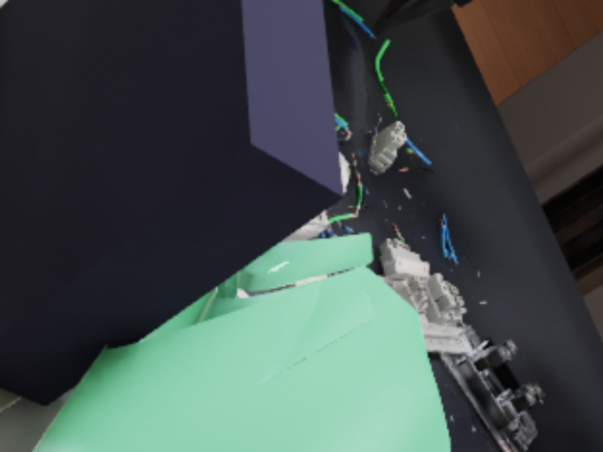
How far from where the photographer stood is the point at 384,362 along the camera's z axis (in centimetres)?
89.5

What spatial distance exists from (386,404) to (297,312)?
0.248 feet

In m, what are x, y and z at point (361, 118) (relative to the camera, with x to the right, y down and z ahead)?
(0.054, -0.098, 1.399)

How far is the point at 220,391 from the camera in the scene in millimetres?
863

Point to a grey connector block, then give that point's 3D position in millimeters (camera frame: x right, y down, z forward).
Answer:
[378,152], at (68, -65, 1362)

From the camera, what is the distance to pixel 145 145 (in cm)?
83.6

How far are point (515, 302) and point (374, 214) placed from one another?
0.598 feet

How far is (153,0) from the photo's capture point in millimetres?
900

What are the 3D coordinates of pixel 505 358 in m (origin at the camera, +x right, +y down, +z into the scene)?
(0.170, 0.111, 1.279)

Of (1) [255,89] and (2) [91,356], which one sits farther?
(2) [91,356]

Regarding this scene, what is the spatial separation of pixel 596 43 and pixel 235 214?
249.8cm

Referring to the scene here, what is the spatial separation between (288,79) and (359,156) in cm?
55.1

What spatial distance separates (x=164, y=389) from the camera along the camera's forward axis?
85.6 centimetres

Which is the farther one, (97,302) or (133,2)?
(133,2)

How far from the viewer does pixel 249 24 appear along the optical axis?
0.815 m

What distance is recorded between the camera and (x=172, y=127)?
821mm

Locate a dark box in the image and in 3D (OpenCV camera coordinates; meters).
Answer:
(203, 74), at (-0.053, -0.082, 0.820)

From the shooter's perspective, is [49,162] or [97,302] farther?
[49,162]

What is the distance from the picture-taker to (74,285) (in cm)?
83.9
